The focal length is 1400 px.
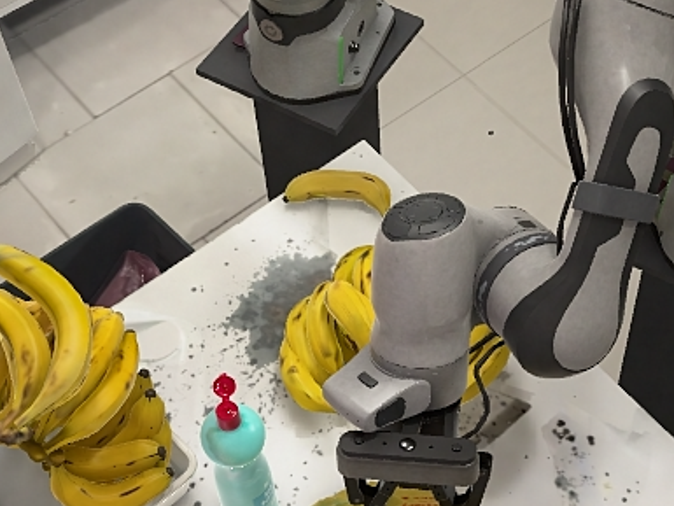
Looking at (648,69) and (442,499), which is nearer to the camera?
(648,69)

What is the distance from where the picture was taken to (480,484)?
1.284 metres

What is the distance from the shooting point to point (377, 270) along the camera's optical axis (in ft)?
3.845

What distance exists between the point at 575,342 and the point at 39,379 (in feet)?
1.803

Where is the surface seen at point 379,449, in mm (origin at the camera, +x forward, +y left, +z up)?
(1188, -36, -167)

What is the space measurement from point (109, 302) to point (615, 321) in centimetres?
122.3

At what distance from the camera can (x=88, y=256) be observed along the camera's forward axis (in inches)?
88.16

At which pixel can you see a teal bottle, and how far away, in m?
(244,461), 1.398 m

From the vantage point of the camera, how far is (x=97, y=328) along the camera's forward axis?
151.4 centimetres

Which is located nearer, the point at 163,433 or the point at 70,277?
the point at 163,433

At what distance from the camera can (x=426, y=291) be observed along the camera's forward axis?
1.153 metres

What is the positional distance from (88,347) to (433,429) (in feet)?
1.216

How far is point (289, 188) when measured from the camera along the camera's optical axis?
1.801m

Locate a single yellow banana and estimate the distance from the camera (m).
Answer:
(342,188), 1.787 m

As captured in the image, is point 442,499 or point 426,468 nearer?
point 426,468

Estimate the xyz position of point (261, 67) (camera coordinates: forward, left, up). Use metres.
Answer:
(1.884, 0.100, 0.248)

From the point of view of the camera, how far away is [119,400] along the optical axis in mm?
1470

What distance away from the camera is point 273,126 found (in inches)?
80.50

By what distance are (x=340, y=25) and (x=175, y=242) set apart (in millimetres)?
523
